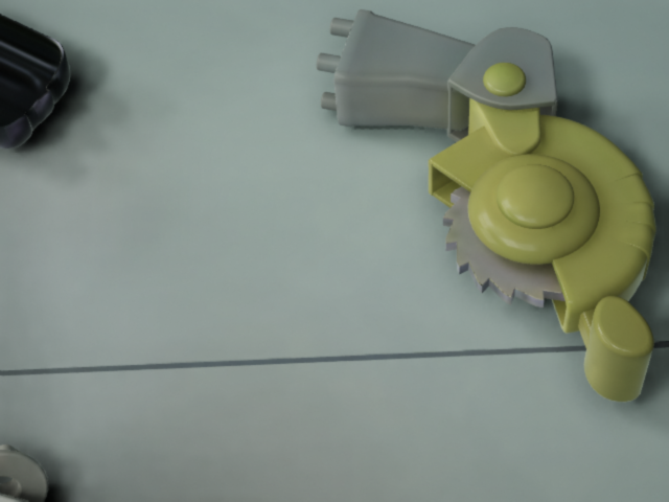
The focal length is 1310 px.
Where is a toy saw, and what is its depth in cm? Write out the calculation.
Pixel: (537, 243)
Edges: (445, 240), (585, 125)
Size in pixels = sqrt((585 - 445)^2 + (240 - 125)^2) = 181 px
Physical size ≈ 7.3 cm
Depth = focal length * physical size / size in pixels = 1310 * 7.3 / 181 = 52.8 cm
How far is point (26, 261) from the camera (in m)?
0.537
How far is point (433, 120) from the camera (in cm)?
54.7
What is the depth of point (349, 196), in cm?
54.5
